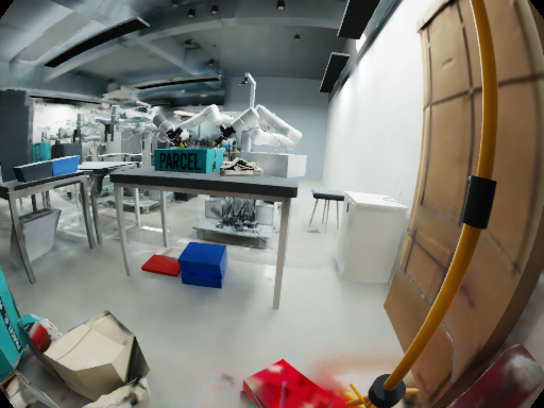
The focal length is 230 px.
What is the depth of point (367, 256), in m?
1.574
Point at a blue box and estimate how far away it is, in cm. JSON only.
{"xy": [206, 273], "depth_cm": 146.1}
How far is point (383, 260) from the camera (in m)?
1.567
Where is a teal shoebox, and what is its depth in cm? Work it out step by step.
Position in the image: (207, 163)
Edge pixels: (188, 147), (188, 172)
Size in the image = 172 − 147 = 25 px
Physical size ≈ 15.3 cm
Depth = focal length × physical size / size in the image = 230 × 15.3 / 25 = 140.8 cm
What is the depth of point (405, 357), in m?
0.370
